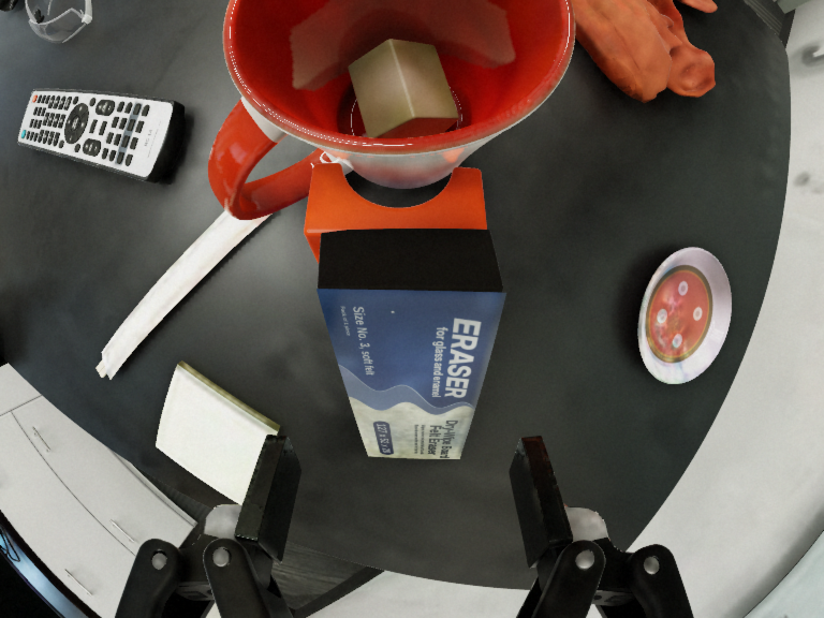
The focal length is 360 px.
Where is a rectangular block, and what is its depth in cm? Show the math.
Pixel: (436, 358)
Endpoints: (331, 343), (493, 343)
Span in the image = 493 - 331 = 162 px
Real span ≈ 4.9 cm
Depth = focal length * real span / span in the image = 360 * 4.9 / 162 = 10.9 cm
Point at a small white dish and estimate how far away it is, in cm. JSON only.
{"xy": [683, 288], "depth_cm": 18.2}
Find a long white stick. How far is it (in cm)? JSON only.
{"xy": [116, 354], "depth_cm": 18.7}
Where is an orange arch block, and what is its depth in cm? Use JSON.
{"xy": [442, 212], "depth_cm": 11.4}
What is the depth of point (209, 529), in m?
0.074
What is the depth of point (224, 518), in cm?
7.7
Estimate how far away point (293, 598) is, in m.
1.277
